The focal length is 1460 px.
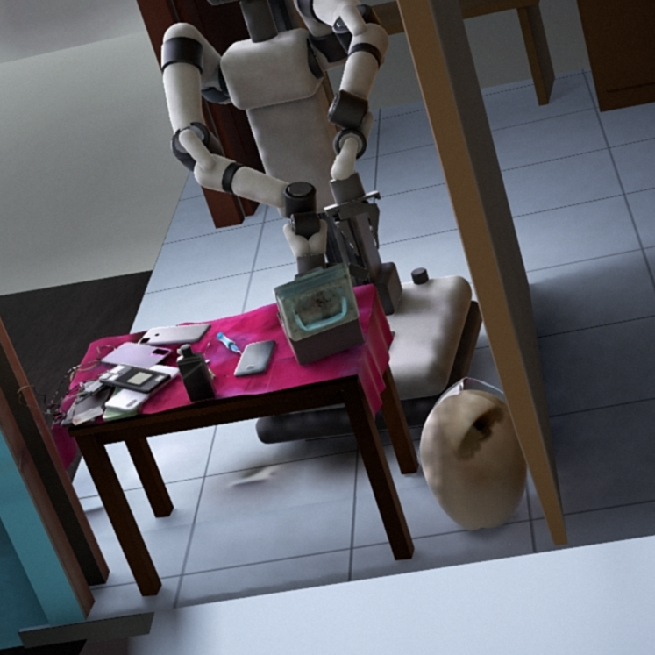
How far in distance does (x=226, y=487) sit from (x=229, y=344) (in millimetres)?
542

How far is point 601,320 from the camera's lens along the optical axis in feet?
11.854

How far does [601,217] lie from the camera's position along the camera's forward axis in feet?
13.564

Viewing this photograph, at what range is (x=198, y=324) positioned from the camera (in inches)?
123.75

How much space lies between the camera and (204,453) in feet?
11.762

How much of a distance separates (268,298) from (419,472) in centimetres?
118.9

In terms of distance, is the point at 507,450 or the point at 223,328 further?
the point at 223,328

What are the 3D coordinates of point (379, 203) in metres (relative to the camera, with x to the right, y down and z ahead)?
(0.167, -0.398, 4.698)

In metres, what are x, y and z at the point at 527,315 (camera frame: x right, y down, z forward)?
(0.464, -0.029, 3.388)

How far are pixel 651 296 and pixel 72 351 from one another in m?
1.800

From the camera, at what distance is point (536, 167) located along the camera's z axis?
4.592 m

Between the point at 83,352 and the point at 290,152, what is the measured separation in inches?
57.01

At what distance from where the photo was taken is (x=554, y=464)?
3.060m

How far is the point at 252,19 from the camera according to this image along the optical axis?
311.3 centimetres

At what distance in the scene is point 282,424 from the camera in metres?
3.403

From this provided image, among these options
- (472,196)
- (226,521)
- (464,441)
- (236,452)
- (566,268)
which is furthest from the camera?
(566,268)

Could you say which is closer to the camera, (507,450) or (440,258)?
(507,450)

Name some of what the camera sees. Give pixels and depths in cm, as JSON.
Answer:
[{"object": "storage box", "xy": [320, 318], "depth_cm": 278.0}, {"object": "black bottle", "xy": [194, 365], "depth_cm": 280.1}, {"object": "purple back cover", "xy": [167, 338], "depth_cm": 312.9}, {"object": "cream rounded shell", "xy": [478, 495], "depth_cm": 287.4}]
